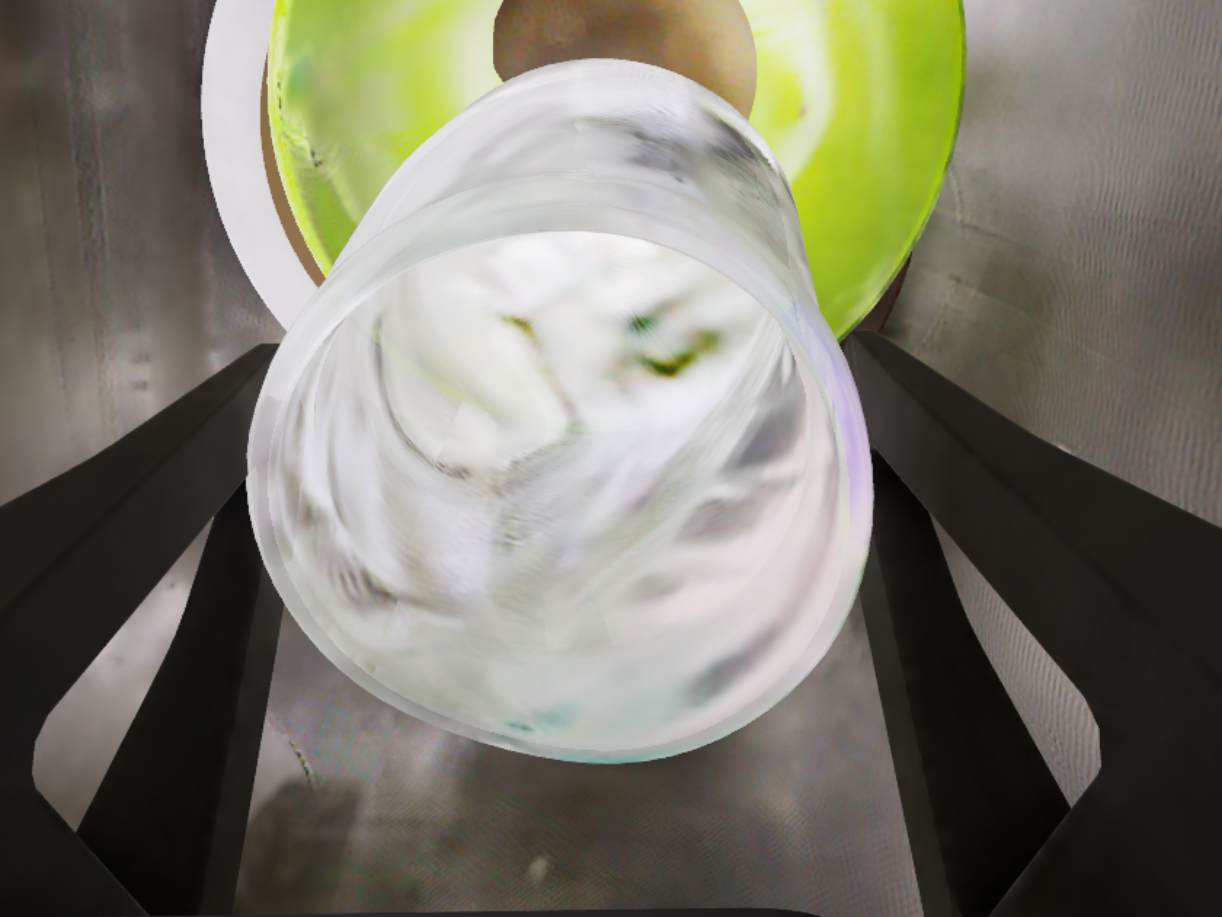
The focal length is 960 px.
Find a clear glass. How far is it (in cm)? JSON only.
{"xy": [658, 419], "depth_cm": 21.2}
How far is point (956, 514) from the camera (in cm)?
8.6
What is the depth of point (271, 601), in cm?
11.1
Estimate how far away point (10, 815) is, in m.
0.06
